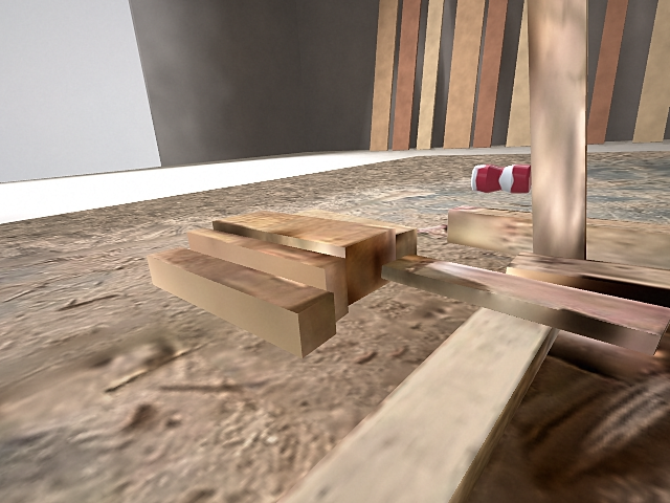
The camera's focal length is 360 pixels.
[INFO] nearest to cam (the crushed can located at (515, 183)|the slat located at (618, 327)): The slat.
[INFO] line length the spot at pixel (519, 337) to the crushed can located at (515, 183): 76.7 centimetres.
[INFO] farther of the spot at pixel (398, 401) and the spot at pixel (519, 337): The spot at pixel (519, 337).
